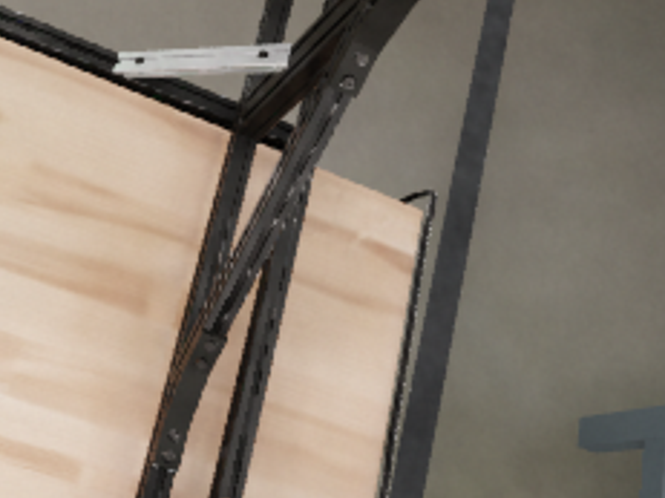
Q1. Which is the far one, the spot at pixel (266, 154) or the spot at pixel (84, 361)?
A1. The spot at pixel (266, 154)

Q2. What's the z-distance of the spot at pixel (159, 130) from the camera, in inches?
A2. About 29.8 in

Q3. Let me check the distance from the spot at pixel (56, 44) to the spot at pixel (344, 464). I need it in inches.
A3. About 16.2 in

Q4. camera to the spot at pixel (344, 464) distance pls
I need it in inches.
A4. About 29.7 in

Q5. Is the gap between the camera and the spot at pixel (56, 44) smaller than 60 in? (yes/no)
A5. Yes

